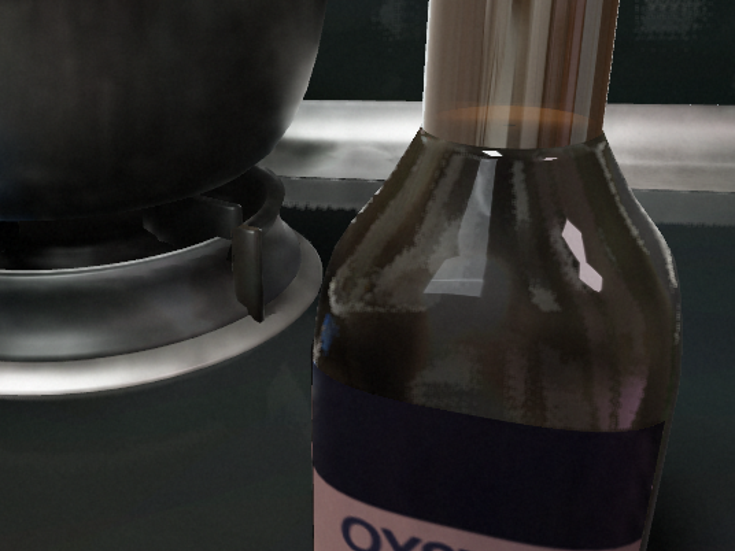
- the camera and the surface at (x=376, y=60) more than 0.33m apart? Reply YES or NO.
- YES
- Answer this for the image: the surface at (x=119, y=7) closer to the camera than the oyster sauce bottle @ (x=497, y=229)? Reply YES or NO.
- NO
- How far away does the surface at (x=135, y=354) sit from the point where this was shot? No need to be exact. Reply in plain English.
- It's about 0.31m away.
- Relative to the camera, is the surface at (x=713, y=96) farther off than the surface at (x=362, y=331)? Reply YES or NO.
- YES
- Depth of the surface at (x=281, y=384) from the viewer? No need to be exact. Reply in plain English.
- About 0.31m from the camera.
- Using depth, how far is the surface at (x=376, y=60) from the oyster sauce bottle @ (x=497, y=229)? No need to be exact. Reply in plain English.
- About 0.44m apart.
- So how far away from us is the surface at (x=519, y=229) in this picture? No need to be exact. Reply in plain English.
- The surface at (x=519, y=229) sits about 0.15m away.
